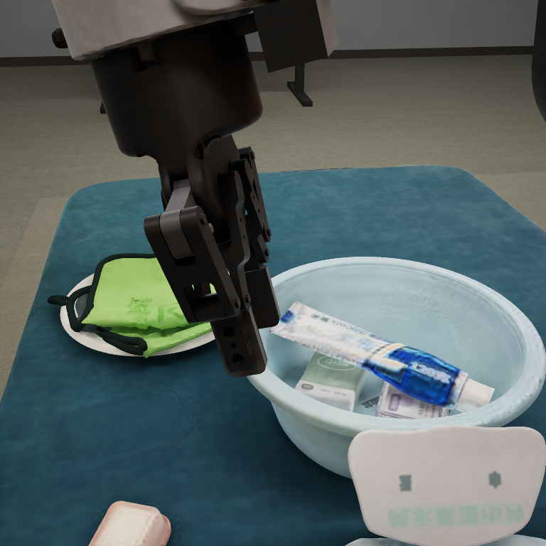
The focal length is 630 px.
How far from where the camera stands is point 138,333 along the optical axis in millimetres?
652

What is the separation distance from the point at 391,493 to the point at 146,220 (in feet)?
0.790

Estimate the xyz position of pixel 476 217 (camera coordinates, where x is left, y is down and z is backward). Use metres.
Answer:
(-0.311, -0.085, -0.957)

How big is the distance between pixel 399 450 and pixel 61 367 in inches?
14.68

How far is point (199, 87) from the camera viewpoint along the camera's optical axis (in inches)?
10.80

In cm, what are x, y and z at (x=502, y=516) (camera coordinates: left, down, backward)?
(-14.5, 15.4, -39.5)

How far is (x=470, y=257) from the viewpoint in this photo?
0.842m

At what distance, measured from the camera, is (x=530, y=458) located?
15.73 inches

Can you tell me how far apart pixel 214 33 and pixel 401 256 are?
1.995ft

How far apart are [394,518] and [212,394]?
0.245 metres

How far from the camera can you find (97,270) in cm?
74.0

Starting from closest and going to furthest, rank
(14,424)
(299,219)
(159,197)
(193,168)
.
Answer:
(193,168) → (14,424) → (299,219) → (159,197)

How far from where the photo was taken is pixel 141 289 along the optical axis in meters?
0.723

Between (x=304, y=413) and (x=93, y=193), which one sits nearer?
(x=304, y=413)

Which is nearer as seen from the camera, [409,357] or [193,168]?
[193,168]

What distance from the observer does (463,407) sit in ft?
1.692

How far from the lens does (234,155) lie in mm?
343

